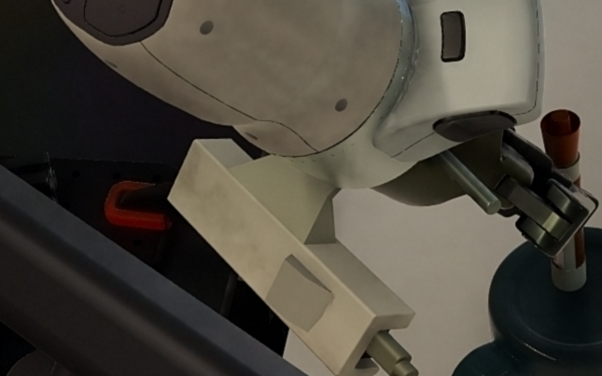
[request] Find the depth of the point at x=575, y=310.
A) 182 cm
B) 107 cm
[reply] B) 107 cm
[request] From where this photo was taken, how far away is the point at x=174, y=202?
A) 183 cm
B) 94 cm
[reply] B) 94 cm
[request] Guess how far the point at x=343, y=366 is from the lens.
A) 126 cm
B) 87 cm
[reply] B) 87 cm
